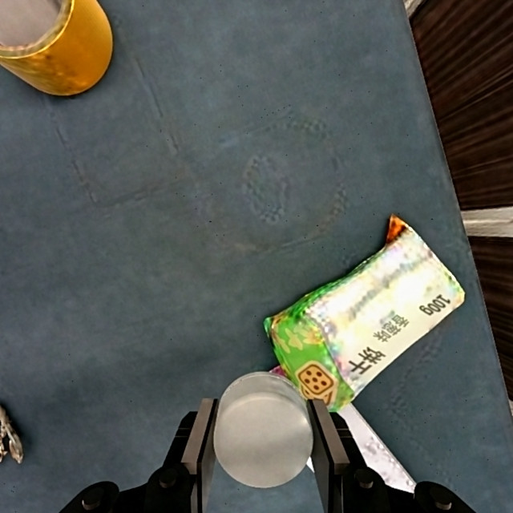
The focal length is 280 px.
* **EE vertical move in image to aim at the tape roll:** Up.
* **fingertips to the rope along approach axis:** 134 mm.
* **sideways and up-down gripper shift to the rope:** 228 mm to the left; 123 mm down.
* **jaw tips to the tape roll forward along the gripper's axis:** 98 mm.
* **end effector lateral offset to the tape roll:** 134 mm to the left.
